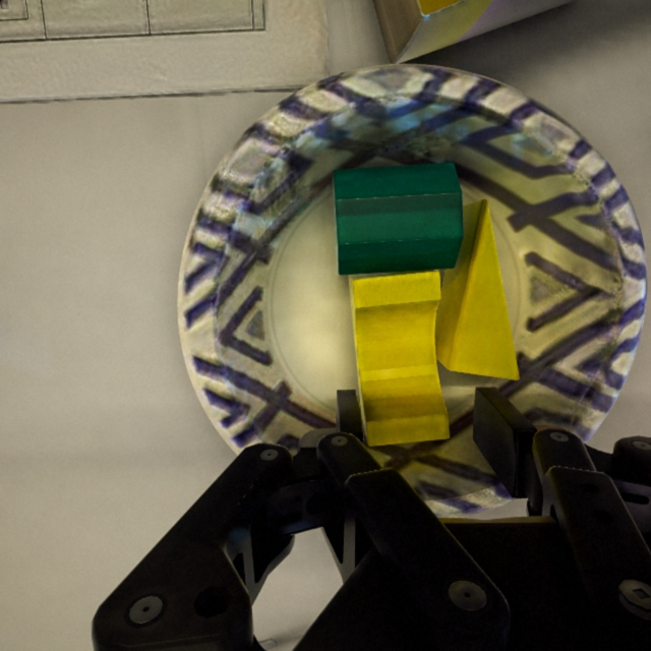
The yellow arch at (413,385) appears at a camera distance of 16.3 cm.
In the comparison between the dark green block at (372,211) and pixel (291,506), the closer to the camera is pixel (291,506).
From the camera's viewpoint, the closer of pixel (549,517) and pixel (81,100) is pixel (549,517).
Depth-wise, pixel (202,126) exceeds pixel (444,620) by 10.8 cm.
